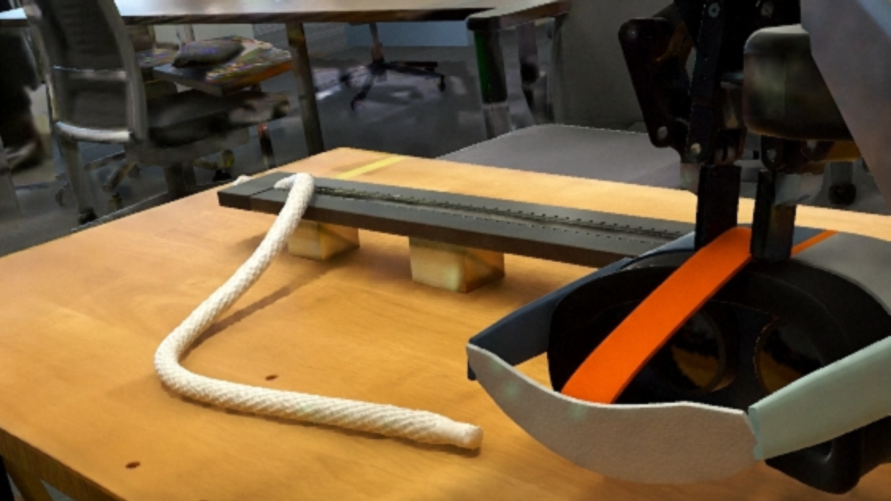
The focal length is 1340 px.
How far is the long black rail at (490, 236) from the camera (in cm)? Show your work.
Physical size: about 6.6 cm
Edges: (484, 286), (495, 198)
Size in the image = sqrt((495 - 484)^2 + (286 - 198)^2) = 89 px
Distance from the camera = focal length * physical size / size in the image = 1340 * 6.6 / 89 = 99.4 cm
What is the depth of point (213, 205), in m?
1.36
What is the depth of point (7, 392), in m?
0.94
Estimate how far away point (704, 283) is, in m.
0.55
